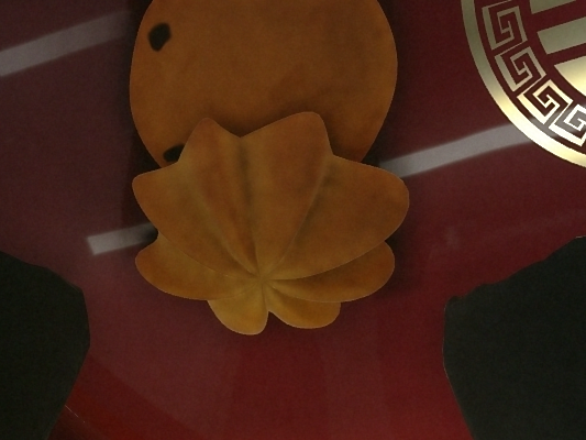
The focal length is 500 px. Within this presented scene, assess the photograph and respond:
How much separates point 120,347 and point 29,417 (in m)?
0.041

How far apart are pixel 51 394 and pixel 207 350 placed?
0.039 meters

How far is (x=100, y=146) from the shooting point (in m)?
0.086

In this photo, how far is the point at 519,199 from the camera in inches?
3.53

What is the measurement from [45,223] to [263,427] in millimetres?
62

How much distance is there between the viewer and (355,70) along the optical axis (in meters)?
0.074

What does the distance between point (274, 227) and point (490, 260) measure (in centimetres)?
4.7

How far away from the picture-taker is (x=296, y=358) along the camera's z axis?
0.102m

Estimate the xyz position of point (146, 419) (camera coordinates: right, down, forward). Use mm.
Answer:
(-32, 44, 108)

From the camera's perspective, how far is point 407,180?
3.48 inches

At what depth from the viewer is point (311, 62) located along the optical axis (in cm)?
7.2

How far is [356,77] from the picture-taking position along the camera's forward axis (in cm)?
7.4

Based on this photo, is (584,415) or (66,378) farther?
(66,378)

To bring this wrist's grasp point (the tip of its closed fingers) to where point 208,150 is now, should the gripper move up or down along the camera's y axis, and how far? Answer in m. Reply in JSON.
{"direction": "up", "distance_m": 0.019}

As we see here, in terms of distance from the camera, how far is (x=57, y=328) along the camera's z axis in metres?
0.067

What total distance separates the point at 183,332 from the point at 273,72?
0.183ft

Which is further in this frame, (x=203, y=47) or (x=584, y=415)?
(x=203, y=47)

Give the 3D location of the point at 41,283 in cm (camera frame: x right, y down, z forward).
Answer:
(-3.2, 0.8, 6.2)

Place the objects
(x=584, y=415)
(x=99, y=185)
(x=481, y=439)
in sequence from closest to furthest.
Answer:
(x=584, y=415), (x=481, y=439), (x=99, y=185)

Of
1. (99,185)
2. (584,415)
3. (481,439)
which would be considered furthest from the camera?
(99,185)

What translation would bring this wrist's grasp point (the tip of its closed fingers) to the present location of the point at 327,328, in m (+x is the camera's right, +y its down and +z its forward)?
(0.012, 0.013, 0.024)

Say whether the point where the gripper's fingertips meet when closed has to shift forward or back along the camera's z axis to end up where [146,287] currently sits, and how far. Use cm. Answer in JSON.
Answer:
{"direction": "forward", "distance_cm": 2.1}

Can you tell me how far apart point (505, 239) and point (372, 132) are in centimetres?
3.4

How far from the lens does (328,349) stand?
0.101 meters

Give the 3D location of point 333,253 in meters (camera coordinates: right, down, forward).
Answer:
(0.006, 0.005, 0.072)

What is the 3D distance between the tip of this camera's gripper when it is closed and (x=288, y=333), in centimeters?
2.8

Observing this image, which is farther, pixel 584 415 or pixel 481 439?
pixel 481 439
